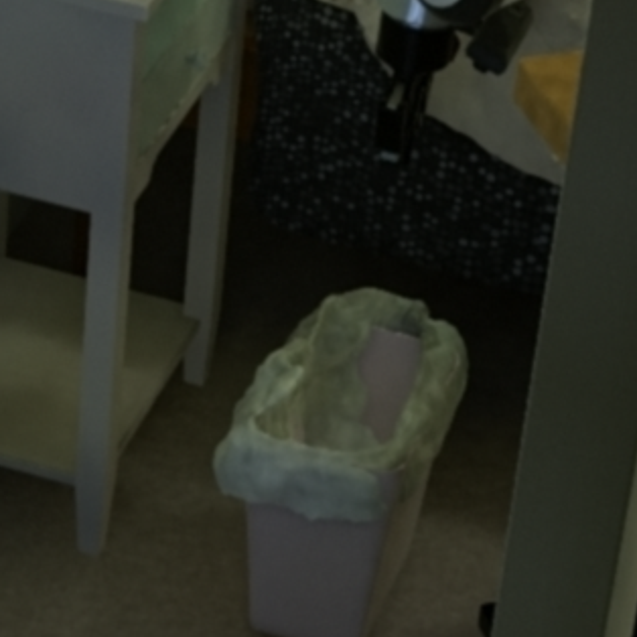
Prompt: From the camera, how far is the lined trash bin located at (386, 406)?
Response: 3.48 m.

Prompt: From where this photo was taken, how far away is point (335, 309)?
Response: 3.43 m.

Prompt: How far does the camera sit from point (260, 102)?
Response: 3.50 m.

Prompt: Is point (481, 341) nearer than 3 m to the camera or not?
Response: No.

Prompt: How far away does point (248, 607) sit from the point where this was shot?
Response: 3.47 m.

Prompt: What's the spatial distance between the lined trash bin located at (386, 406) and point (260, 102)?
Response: 0.35 m.

